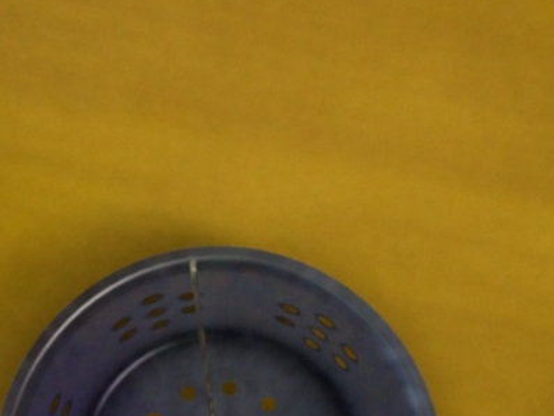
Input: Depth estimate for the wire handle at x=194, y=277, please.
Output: Estimated at 14.3 centimeters.
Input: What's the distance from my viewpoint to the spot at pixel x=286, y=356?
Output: Maybe 17.5 centimeters.
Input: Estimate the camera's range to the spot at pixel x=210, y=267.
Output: The camera is 14.5 centimeters from the spot at pixel x=210, y=267.
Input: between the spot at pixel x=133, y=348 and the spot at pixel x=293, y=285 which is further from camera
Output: The farther one is the spot at pixel x=133, y=348.
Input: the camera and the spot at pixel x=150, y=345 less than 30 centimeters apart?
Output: yes
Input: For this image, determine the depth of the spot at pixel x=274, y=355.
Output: About 17.5 centimeters.
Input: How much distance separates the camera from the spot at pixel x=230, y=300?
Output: Depth: 16.0 centimeters.
